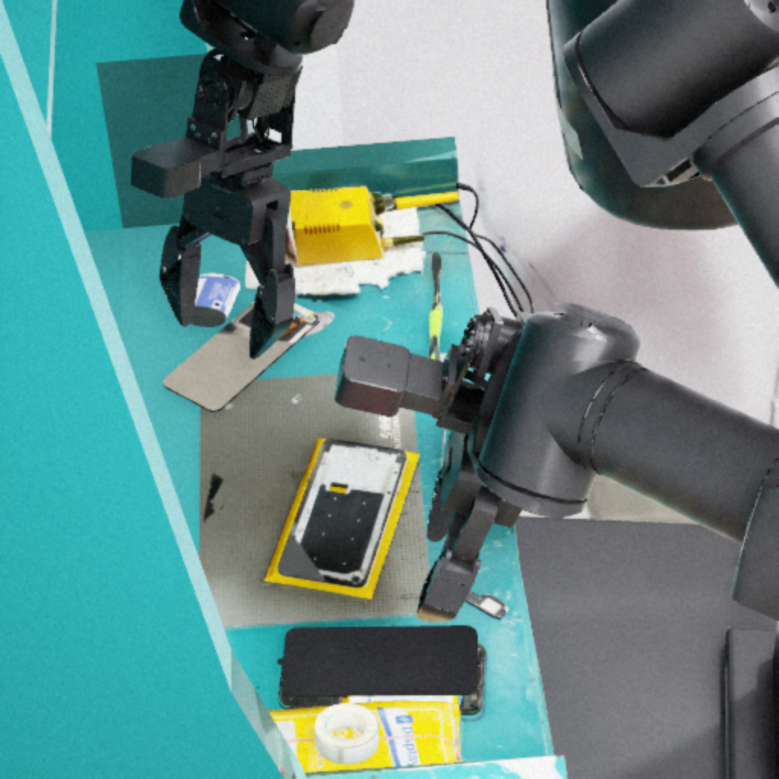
When the yellow soldering station and the white tape roll are compared by camera distance, the farther is the yellow soldering station.
From the lens, the yellow packet @ (378, 560) is about 1.86 metres away.
The white tape roll is approximately 0.05 metres in width.
Seen from the camera, the blue-and-white container @ (212, 291) lies at a depth of 2.09 metres.
